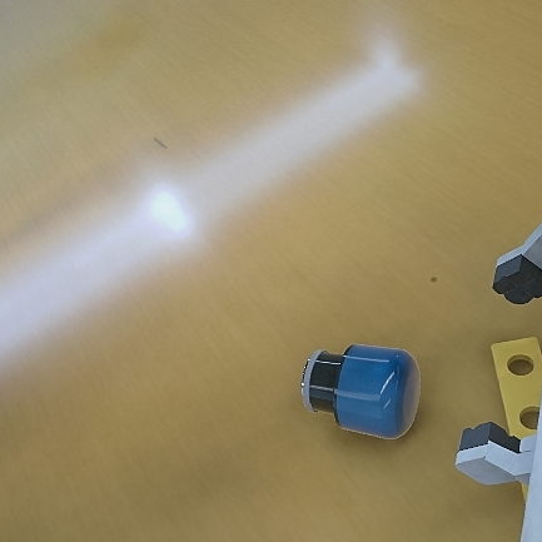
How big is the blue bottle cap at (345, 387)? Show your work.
Actual size ≈ 5.6 cm
Endpoints: (301, 383), (419, 396)
Size in pixels = √((419 - 301)² + (396 - 383)²) = 119 px
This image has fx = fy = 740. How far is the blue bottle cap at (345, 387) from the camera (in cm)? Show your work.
Distance from the camera = focal length · actual size / size in pixels = 740 · 5.6 / 119 = 34.8 cm
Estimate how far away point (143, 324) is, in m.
0.471
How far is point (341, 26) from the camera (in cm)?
61.4
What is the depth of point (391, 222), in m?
0.460
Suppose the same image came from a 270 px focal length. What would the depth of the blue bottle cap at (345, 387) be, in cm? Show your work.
Distance from the camera = focal length · actual size / size in pixels = 270 · 5.6 / 119 = 12.7 cm
